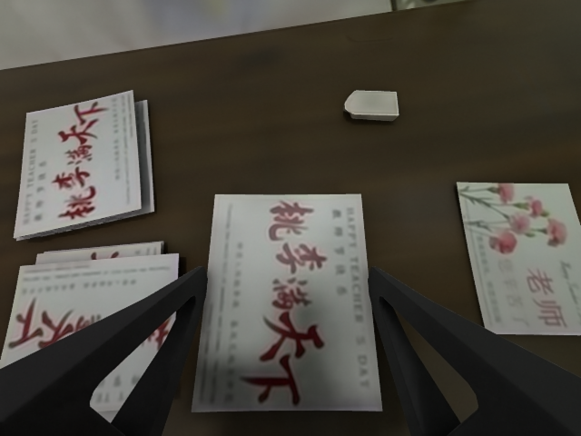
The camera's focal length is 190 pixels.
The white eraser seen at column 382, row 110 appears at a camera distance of 16.6 centimetres.
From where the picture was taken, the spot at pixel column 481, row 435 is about 4.6 centimetres away.
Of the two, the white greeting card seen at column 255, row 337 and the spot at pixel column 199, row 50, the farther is the spot at pixel column 199, row 50.
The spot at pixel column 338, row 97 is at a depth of 18.3 centimetres.
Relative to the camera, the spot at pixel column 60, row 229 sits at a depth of 14.8 centimetres.
